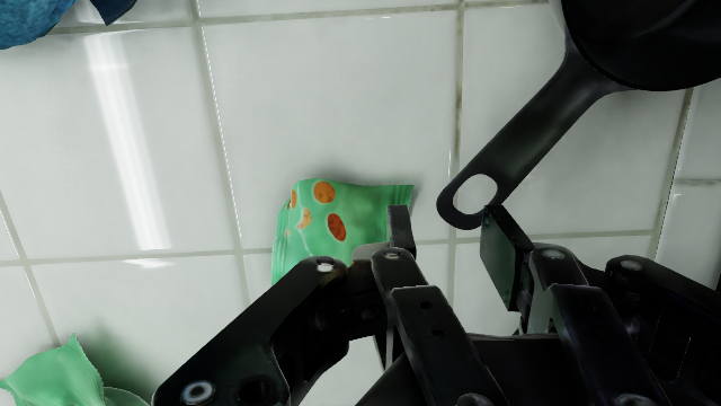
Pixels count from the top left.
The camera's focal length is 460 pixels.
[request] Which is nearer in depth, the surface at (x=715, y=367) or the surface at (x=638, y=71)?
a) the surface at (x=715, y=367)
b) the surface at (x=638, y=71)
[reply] a)
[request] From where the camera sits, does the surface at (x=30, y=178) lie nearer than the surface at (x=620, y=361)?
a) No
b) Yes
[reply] a)
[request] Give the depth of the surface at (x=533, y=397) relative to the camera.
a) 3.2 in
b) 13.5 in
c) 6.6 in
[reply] a)
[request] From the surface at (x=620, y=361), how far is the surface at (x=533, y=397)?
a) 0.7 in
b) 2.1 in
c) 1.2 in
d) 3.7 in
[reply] a)
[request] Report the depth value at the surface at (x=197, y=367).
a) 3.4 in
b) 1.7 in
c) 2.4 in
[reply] a)
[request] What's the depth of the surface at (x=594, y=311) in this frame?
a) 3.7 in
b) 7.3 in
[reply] a)
